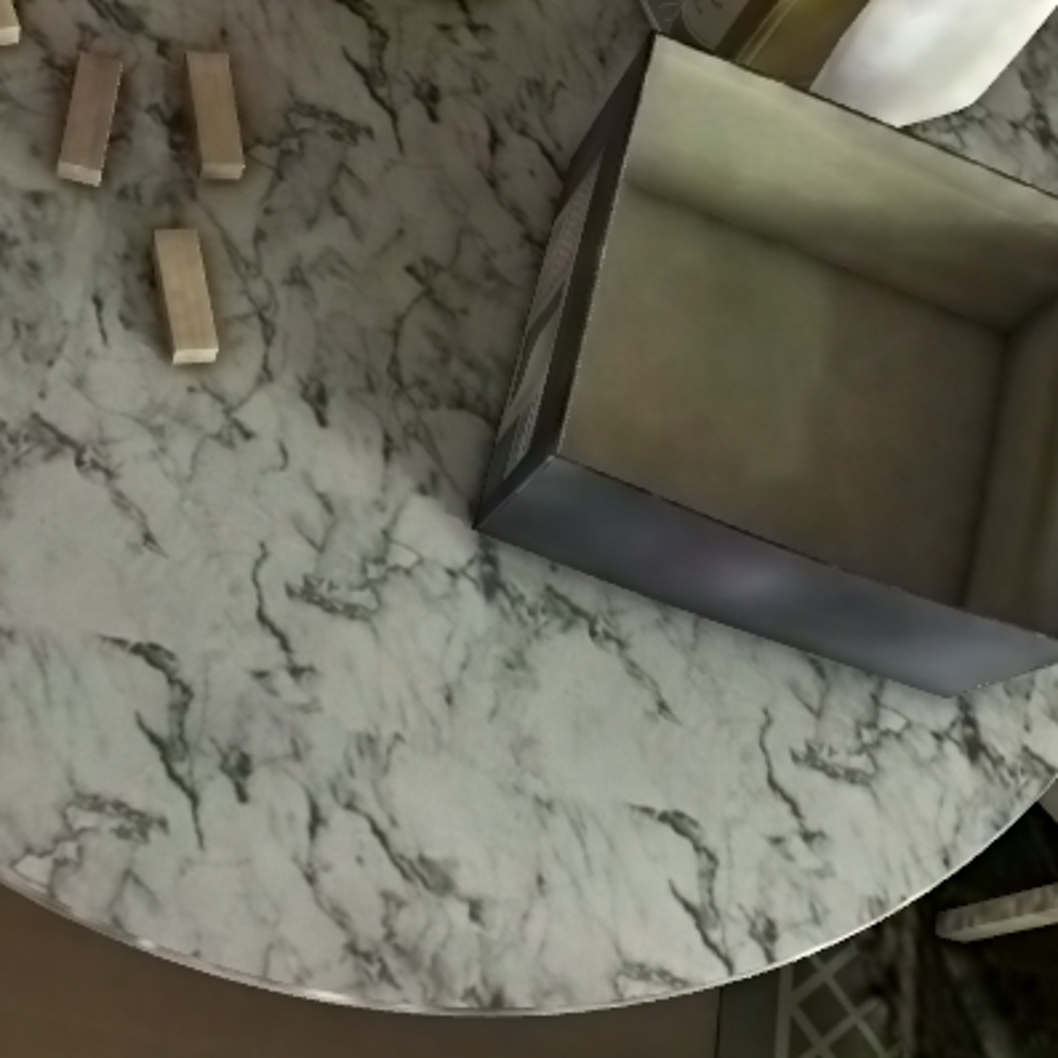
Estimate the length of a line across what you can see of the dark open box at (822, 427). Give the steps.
True span: about 29.6 cm
Endpoints: (754, 634), (919, 138)
Span in the image = sqrt((919 - 754)^2 + (634 - 138)^2) = 523 px
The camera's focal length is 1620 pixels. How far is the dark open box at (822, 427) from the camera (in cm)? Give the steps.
Distance = focal length * true span / span in the image = 1620 * 29.6 / 523 = 91.7 cm
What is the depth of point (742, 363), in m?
0.972
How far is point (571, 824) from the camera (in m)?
0.867
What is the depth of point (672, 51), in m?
0.891
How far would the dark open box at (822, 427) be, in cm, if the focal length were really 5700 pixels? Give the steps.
Distance = focal length * true span / span in the image = 5700 * 29.6 / 523 = 322.6 cm
